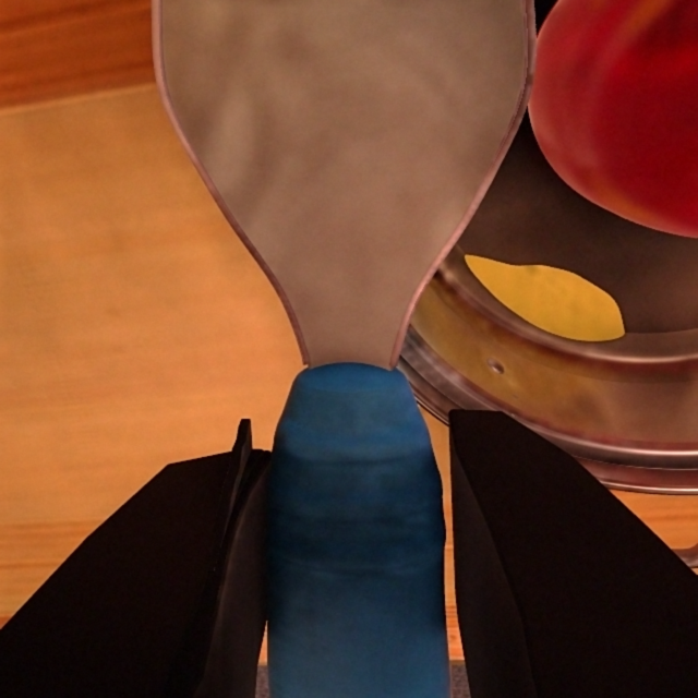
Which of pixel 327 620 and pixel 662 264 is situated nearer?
pixel 327 620

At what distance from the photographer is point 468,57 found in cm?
6.1

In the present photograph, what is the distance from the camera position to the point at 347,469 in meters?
0.069

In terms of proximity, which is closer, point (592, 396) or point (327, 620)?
point (327, 620)

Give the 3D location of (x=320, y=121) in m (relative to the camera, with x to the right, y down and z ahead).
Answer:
(-0.003, -0.022, 0.067)

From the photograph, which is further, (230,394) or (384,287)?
(230,394)

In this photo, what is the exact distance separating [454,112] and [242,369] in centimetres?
8.8

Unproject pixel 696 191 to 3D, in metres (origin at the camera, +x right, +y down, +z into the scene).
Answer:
(0.036, -0.017, 0.074)

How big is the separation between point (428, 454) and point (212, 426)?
86 mm

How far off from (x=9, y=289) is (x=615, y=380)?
0.115m

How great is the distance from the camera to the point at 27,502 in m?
0.166

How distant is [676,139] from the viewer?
0.069 meters

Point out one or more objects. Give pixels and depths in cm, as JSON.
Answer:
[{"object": "yellow rag", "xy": [574, 302], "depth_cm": 11.7}]

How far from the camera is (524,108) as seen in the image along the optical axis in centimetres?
6.1

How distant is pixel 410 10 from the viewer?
0.061 metres

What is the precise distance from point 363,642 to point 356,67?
0.058m

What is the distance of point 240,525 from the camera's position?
61mm

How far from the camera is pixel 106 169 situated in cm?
12.6
